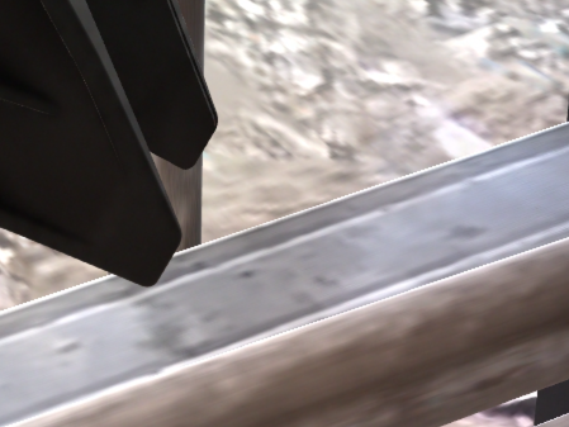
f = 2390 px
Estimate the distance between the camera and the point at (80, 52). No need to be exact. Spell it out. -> fifteen inches
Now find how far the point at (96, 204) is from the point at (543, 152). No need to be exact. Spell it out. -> twenty-two inches
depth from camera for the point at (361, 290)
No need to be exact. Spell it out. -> thirty-four inches
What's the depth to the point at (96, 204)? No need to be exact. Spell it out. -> sixteen inches
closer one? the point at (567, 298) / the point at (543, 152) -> the point at (567, 298)
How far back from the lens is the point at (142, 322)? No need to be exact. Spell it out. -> thirty-three inches
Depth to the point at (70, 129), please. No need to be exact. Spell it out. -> fifteen inches
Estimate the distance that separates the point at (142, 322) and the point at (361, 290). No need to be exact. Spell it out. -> three inches
